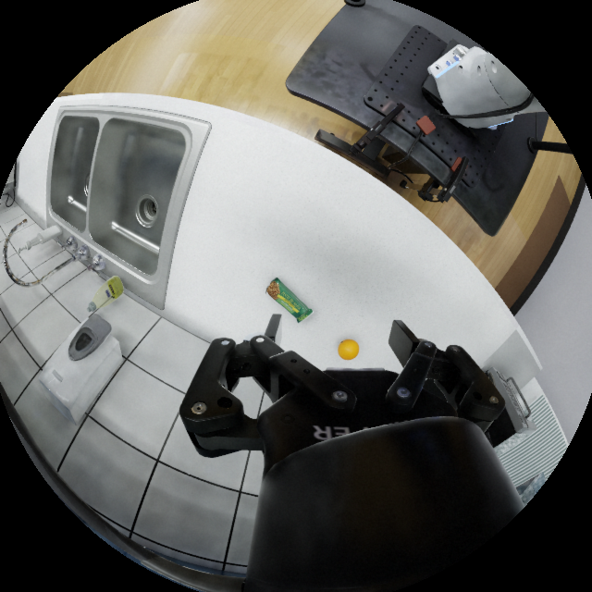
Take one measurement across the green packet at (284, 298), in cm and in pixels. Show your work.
Physical size ≈ 12.2 cm
Edge pixels: (270, 284), (306, 318)
Size in the image = √((306 − 270)² + (318 − 284)²) = 50 px
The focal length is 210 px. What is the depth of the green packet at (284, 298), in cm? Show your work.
Depth = focal length × physical size / size in the image = 210 × 12.2 / 50 = 51.2 cm
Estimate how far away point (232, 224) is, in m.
0.44
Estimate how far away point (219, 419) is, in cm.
6.1
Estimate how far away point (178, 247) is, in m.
0.48
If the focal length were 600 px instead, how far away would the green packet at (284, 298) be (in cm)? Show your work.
Depth = focal length × physical size / size in the image = 600 × 12.2 / 50 = 146.4 cm
